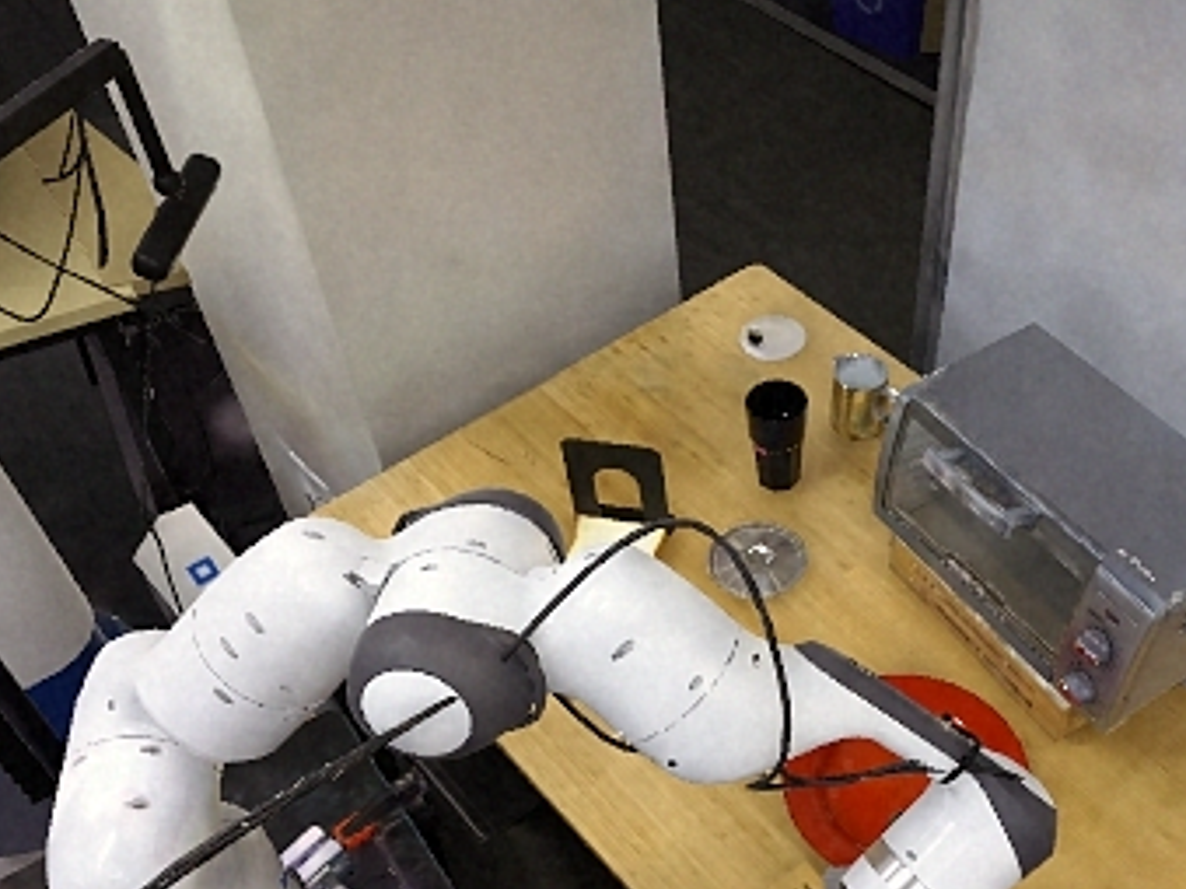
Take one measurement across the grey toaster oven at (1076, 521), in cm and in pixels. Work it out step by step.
True span ≈ 27.7 cm
Opposite edges: (983, 620), (1168, 426)
Span in pixels = √((1168 - 983)² + (620 - 426)²) = 268 px
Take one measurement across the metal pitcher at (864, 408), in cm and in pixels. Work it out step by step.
True span ≈ 11.0 cm
Opposite edges: (864, 354), (864, 440)
Span in pixels = 440 - 354 = 86 px
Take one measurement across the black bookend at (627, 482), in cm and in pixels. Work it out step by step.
True span ≈ 11.7 cm
Opposite edges: (567, 476), (664, 486)
Span in pixels = √((664 - 567)² + (486 - 476)²) = 98 px
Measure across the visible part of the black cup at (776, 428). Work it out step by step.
True span ≈ 13.6 cm
Opposite edges: (776, 378), (776, 489)
Span in pixels = 489 - 378 = 111 px
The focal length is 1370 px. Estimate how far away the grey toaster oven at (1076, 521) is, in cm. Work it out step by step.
Depth = focal length × true span / span in pixels = 1370 × 27.7 / 268 = 141.6 cm
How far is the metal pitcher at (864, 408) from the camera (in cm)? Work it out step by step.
Depth = focal length × true span / span in pixels = 1370 × 11.0 / 86 = 175.2 cm
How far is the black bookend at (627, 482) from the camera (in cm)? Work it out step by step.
Depth = focal length × true span / span in pixels = 1370 × 11.7 / 98 = 163.6 cm
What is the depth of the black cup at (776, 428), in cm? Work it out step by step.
Depth = focal length × true span / span in pixels = 1370 × 13.6 / 111 = 167.9 cm
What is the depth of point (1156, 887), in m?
1.359
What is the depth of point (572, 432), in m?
1.775
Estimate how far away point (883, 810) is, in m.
1.417
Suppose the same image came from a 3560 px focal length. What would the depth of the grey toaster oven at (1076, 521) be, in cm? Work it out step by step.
Depth = focal length × true span / span in pixels = 3560 × 27.7 / 268 = 368.0 cm
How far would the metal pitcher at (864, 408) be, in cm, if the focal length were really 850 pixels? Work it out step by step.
Depth = focal length × true span / span in pixels = 850 × 11.0 / 86 = 108.7 cm
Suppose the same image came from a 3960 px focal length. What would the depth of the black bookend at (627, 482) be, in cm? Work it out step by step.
Depth = focal length × true span / span in pixels = 3960 × 11.7 / 98 = 472.8 cm
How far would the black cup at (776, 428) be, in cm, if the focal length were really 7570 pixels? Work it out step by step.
Depth = focal length × true span / span in pixels = 7570 × 13.6 / 111 = 927.5 cm
